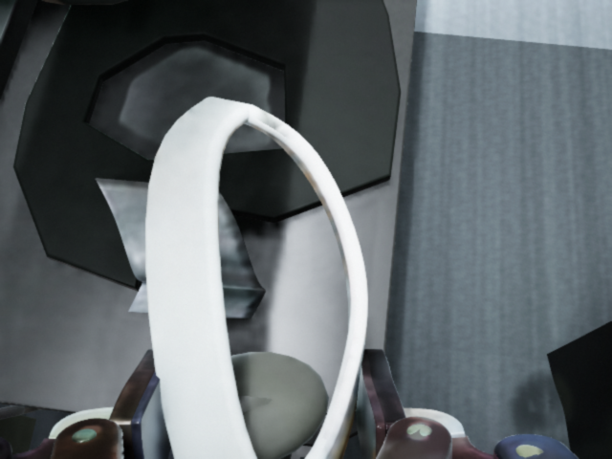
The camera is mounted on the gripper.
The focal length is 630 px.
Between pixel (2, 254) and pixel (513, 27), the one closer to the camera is pixel (2, 254).
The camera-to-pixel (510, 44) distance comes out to 128.4 centimeters.
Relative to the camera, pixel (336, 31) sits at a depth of 24.5 centimeters.
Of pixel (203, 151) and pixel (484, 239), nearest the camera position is pixel (203, 151).
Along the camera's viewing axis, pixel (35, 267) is 21.4 centimeters out.
